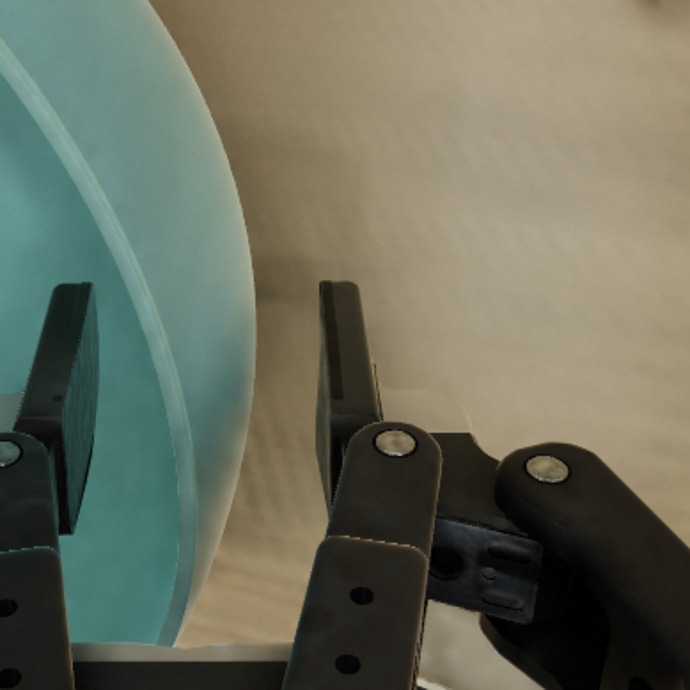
Question: Please report the distance between the lens and the point at (78, 73).
1) 322mm
2) 132mm
3) 84mm
4) 206mm
Answer: 2

Question: depth of the point at (669, 387)
1) 198mm
2) 425mm
3) 43mm
4) 92mm
Answer: 1

Question: Which is at a greater distance from the camera, the point at (474, 284) or the point at (334, 630)?
1) the point at (474, 284)
2) the point at (334, 630)
Answer: 1

Question: Estimate how far from the lens the point at (323, 222) is.
1) 132mm
2) 204mm
3) 316mm
Answer: 2

